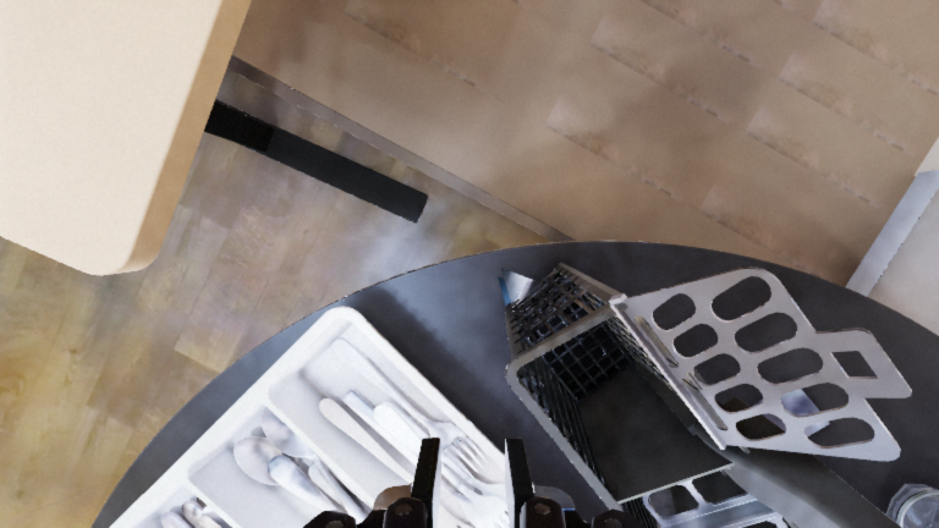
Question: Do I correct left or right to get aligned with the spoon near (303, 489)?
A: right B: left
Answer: B

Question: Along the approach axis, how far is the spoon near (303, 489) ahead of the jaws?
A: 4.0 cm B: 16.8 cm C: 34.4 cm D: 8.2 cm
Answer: B

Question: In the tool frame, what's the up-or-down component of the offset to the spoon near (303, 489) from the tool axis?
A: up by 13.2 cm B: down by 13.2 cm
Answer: B

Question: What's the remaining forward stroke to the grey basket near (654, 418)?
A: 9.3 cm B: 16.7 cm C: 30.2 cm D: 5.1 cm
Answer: A

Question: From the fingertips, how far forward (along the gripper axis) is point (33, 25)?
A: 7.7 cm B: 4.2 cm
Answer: B

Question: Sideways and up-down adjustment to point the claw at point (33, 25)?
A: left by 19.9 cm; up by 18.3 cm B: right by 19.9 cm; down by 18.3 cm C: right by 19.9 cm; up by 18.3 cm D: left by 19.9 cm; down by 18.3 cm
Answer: A

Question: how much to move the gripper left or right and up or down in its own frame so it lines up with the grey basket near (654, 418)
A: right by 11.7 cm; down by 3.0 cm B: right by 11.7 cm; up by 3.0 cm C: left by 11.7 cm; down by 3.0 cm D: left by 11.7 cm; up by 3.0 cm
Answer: A

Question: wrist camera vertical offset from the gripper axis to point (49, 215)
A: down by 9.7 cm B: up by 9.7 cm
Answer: B

